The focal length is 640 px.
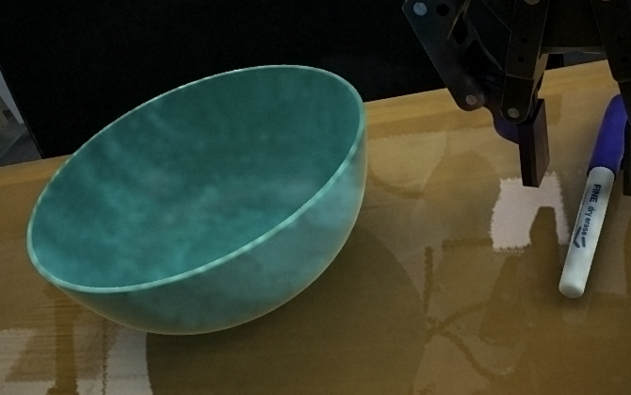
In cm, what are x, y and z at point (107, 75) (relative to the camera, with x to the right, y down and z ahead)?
(-17.5, -10.2, 53.7)

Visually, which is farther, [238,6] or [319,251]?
[238,6]

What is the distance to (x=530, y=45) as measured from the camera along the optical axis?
9.83 inches

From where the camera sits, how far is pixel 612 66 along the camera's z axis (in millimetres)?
239

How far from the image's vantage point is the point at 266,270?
0.830 ft

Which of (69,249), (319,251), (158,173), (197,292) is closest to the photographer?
(197,292)

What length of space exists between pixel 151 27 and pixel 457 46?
0.328 meters

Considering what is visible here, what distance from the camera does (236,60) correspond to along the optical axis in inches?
21.44

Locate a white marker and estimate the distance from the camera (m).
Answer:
(599, 184), 0.292 m

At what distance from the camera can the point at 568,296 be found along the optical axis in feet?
0.860

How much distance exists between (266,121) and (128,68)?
0.212 m

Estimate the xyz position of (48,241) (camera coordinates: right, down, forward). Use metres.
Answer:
(-0.130, 0.022, 0.312)

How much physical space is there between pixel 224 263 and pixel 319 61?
337mm

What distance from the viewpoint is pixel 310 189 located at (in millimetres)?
362

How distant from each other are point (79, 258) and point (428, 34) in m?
0.205

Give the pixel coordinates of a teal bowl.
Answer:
(132,213)

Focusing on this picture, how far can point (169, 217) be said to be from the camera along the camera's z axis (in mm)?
378

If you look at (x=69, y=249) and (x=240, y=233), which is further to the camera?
(x=240, y=233)

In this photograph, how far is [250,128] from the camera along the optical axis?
15.20 inches
